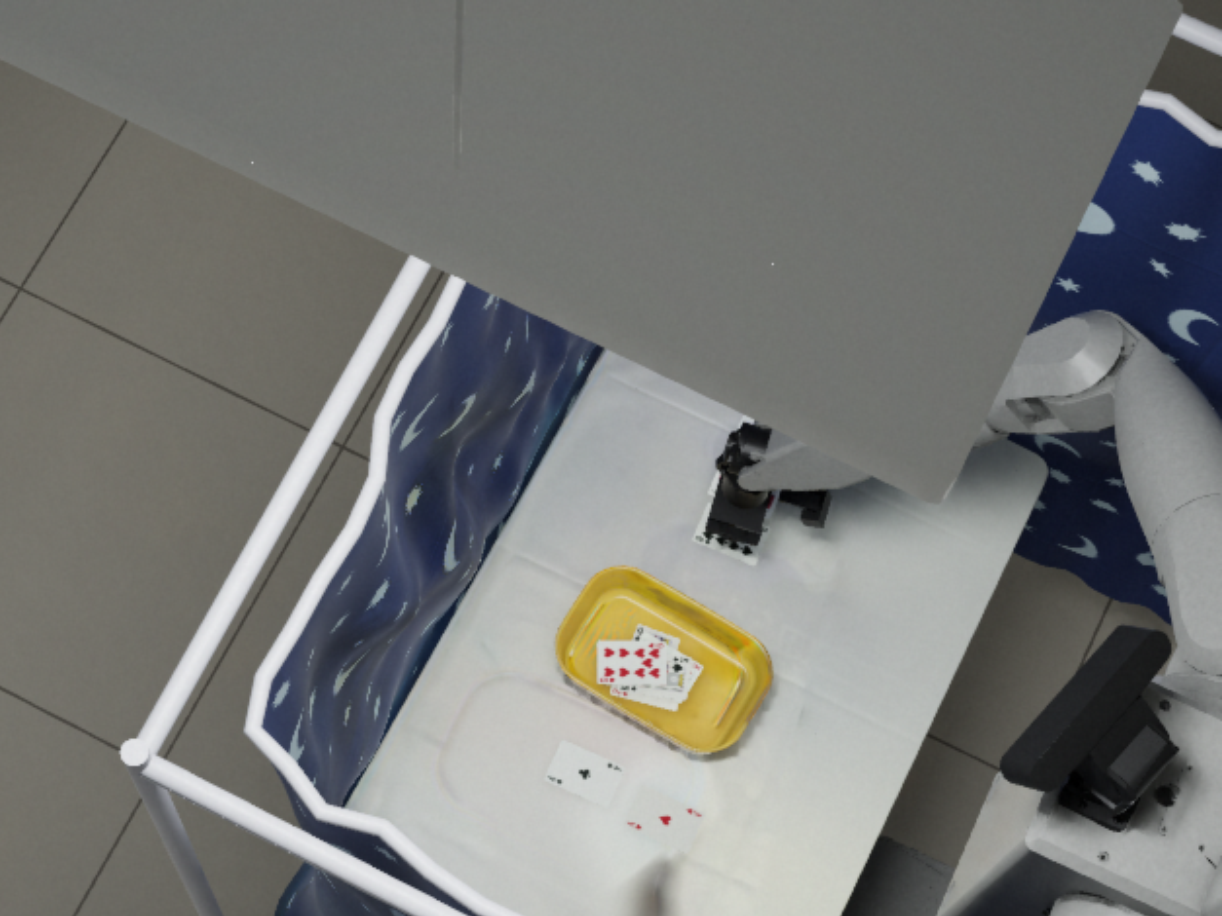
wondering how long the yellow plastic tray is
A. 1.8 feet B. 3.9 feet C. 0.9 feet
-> C. 0.9 feet
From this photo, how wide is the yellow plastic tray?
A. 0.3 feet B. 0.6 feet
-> B. 0.6 feet
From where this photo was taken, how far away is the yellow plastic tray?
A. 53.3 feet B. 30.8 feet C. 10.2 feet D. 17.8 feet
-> C. 10.2 feet
